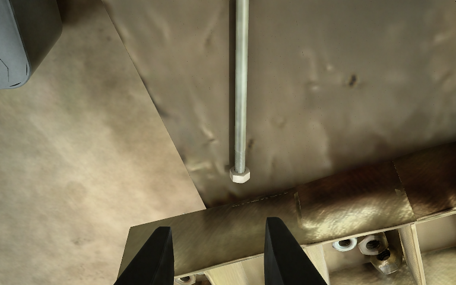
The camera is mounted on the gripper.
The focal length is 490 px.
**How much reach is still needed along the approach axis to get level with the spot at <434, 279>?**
8.0 cm.

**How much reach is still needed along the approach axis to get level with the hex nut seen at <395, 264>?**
8.4 cm.

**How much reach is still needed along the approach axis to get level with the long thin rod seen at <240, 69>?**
9.4 cm.

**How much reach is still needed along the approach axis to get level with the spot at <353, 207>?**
7.8 cm.

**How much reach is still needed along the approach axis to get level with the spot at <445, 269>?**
8.4 cm.

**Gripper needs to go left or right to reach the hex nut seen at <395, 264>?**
Right.

